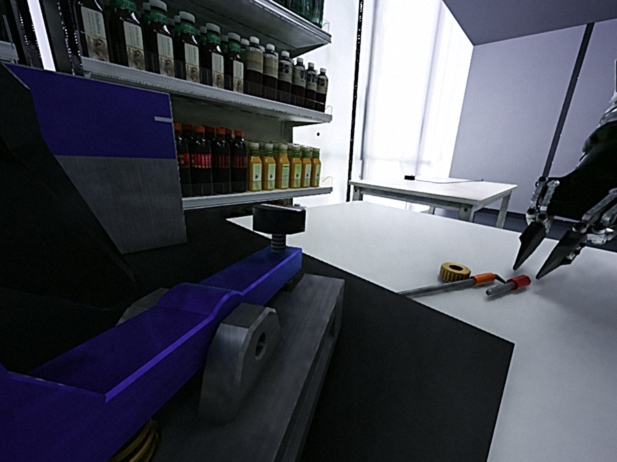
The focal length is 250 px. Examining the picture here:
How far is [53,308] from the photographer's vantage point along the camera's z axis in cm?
16.3

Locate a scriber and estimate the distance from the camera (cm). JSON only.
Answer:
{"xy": [481, 278], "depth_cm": 22.3}

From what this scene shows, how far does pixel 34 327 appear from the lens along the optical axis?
147 millimetres

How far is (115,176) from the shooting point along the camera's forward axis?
8.72 inches

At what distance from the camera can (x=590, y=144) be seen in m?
0.245

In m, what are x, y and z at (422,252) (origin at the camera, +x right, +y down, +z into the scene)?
(0.157, 0.028, 0.310)

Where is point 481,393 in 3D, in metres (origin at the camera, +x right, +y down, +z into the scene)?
(0.075, 0.069, 0.096)

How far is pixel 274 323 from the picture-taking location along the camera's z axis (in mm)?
81

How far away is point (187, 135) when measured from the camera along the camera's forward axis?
0.971m

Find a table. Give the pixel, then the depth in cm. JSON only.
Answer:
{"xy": [468, 201], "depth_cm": 80.5}

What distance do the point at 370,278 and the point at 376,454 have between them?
17.1 cm

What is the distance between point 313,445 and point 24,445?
0.076m

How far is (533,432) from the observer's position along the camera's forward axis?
0.327 feet

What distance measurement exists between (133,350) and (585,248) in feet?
1.819

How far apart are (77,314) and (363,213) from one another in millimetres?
445

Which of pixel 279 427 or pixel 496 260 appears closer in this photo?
pixel 279 427

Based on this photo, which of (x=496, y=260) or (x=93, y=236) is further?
(x=496, y=260)

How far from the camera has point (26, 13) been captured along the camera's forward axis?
1.816 ft

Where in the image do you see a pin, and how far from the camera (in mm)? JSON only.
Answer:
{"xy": [517, 283], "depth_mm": 211}

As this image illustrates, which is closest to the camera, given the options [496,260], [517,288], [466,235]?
[517,288]
